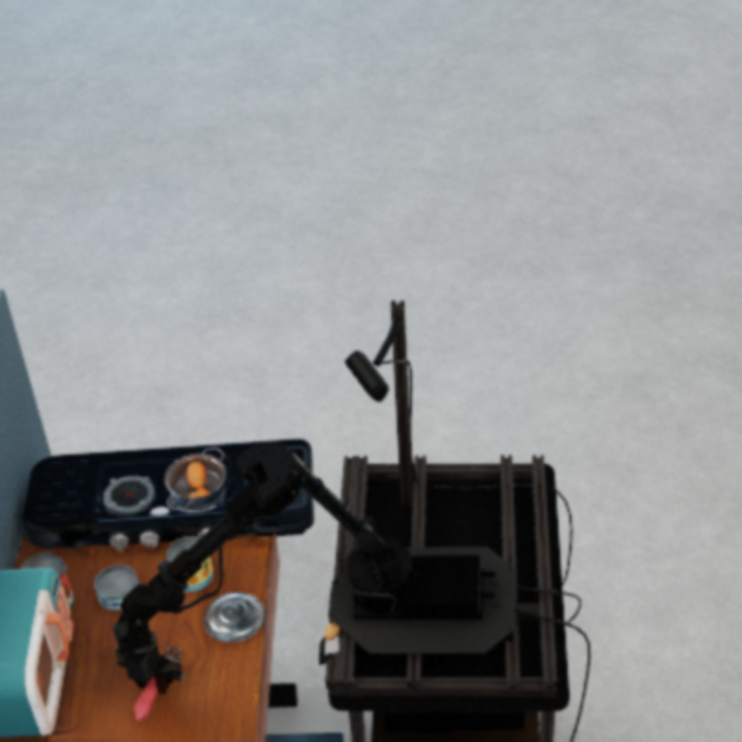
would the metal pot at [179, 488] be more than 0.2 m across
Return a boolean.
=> false
